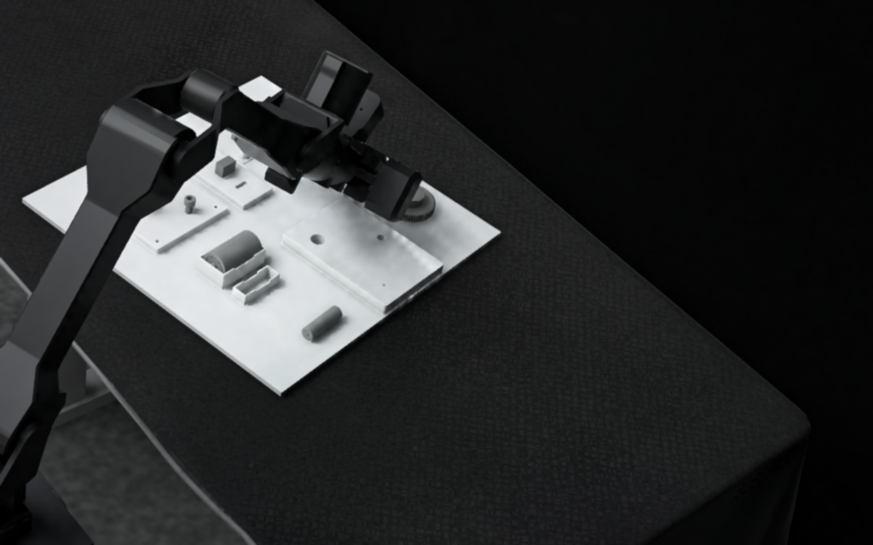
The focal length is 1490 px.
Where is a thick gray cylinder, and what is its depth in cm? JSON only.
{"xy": [222, 260], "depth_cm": 157.4}
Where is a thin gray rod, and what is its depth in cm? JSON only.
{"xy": [328, 314], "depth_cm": 156.8}
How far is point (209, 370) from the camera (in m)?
1.505
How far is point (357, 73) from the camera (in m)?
1.522
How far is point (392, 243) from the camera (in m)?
1.674
